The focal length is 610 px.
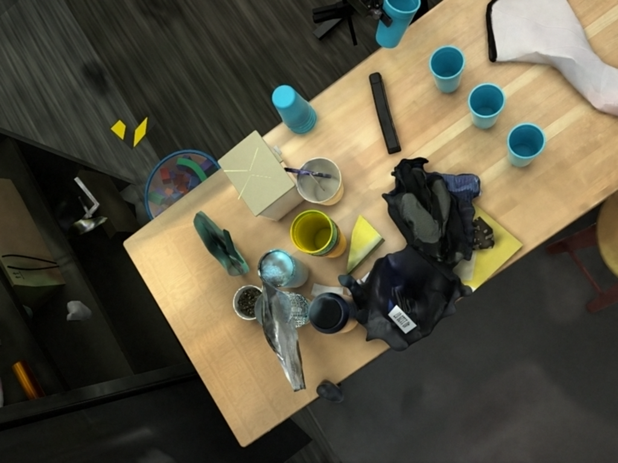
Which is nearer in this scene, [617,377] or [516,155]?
[516,155]

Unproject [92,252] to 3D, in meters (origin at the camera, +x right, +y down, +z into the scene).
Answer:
(-0.812, 0.078, 2.297)

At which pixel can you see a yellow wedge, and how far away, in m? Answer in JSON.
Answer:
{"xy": [366, 234], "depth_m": 1.388}

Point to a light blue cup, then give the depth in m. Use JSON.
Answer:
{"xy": [486, 112], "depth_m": 1.405}

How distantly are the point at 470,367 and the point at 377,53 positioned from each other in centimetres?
132.6

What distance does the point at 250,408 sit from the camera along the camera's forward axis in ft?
4.733

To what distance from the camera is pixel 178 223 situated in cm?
155.2

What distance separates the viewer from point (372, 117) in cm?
147.0

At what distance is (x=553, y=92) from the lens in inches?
54.28

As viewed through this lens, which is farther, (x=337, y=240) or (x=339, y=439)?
(x=339, y=439)

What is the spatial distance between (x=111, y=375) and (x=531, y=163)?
4.251ft

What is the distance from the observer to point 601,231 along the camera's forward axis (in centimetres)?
163.9

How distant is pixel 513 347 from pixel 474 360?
0.490 feet

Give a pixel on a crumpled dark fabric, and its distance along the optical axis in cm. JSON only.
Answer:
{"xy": [387, 308], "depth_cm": 136.7}

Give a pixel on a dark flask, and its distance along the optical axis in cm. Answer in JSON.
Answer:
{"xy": [335, 315], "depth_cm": 123.9}

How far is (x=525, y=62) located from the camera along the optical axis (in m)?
1.402

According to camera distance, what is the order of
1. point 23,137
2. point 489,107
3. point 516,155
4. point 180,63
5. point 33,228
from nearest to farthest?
point 516,155
point 489,107
point 33,228
point 23,137
point 180,63

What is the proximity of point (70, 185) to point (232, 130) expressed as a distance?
0.790 metres

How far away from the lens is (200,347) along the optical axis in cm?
149.3

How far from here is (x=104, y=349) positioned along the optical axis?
5.968ft

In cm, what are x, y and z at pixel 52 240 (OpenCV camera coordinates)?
(-80.0, 2.9, 191.3)
